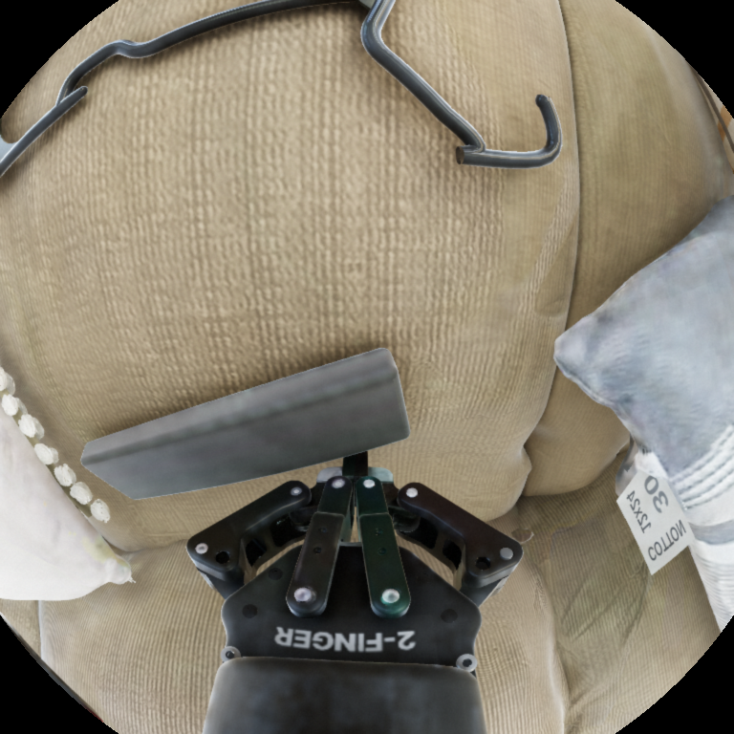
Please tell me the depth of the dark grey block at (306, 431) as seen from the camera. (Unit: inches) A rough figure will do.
Looks like 5in.
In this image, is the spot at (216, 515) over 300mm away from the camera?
no
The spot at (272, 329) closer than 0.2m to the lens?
yes
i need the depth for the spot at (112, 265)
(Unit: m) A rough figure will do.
I'd say 0.09m.
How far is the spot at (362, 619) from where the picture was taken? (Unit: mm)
69mm or so.
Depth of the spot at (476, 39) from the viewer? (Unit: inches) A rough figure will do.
I'd say 3in.
